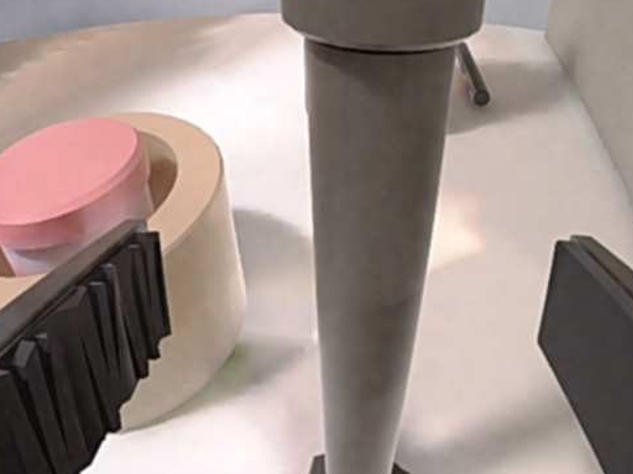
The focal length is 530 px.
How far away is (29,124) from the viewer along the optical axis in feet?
1.11

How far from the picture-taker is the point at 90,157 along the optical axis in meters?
0.15

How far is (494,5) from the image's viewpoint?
803 mm

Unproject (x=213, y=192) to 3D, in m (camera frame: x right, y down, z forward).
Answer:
(-0.030, -0.013, 0.152)

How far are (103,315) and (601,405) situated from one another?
64mm

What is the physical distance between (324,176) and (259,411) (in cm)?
12.3

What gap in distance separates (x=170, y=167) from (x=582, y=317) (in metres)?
0.15

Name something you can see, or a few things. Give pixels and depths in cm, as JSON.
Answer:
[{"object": "grey bolt", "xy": [364, 159], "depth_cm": 5.8}]

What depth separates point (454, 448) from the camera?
0.15 metres

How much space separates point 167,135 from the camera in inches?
7.09

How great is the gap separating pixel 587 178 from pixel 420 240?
0.25m

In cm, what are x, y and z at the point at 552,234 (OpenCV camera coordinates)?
(11.0, -0.3, 23.3)

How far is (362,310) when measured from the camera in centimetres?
7.5

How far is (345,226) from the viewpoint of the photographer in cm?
6.6

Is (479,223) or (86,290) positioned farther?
(479,223)

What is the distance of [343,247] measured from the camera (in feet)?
0.22
